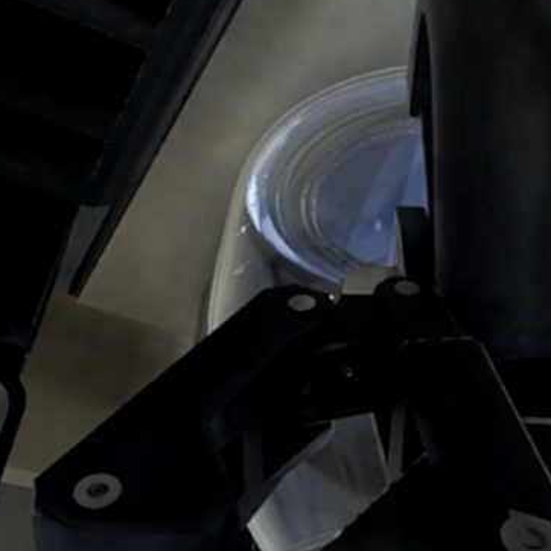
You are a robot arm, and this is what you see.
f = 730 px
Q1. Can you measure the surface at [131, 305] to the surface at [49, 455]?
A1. Approx. 9.5 cm

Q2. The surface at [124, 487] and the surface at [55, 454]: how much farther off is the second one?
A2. Approx. 33.9 cm

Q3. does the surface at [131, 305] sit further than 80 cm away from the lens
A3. Nope

